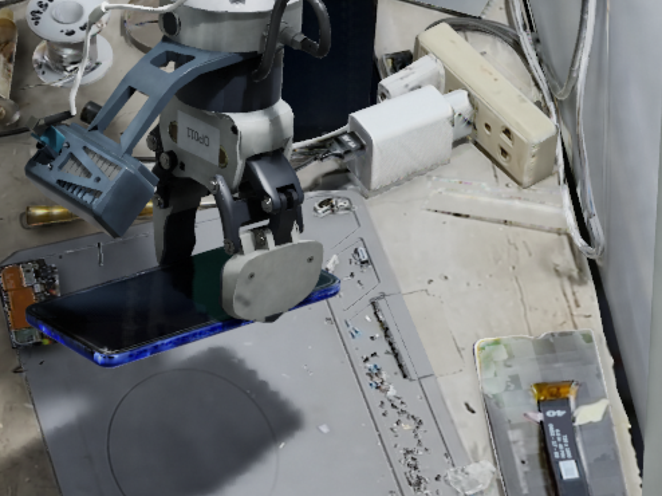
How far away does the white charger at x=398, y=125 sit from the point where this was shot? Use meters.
2.21
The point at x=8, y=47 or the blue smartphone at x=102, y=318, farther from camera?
point at x=8, y=47
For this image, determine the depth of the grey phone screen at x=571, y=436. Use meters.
2.10
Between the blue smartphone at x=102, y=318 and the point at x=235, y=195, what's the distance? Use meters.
0.10
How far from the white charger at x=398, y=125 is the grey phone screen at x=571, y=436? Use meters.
0.23
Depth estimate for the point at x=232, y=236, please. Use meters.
1.97
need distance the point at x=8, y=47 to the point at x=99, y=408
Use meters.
0.29
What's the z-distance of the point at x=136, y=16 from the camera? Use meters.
2.35
